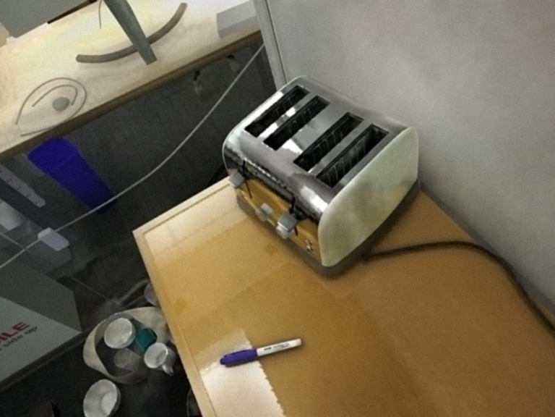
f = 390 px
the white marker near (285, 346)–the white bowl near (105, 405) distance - 116.6 centimeters
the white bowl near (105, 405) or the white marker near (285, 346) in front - The white marker
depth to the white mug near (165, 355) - 150.8 centimeters
